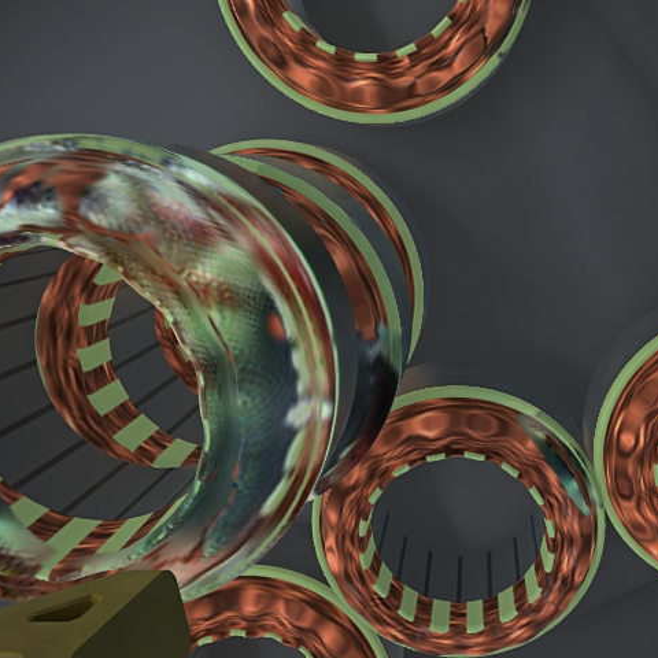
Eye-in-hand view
gripper tip distance to the stator at <272, 32> - 0.226 meters
TCP correction for the spot at pixel <73, 239> - 0.078 meters to the left, 0.014 meters up
the spot at pixel <144, 73> vert. offset from the gripper axis, wrist cam - 0.010 meters up
the spot at pixel <73, 239> distance from lens - 0.158 meters
the spot at pixel <144, 73> left-right relation to gripper - Left
the spot at pixel <144, 73> along-axis distance ahead of gripper - 0.269 meters
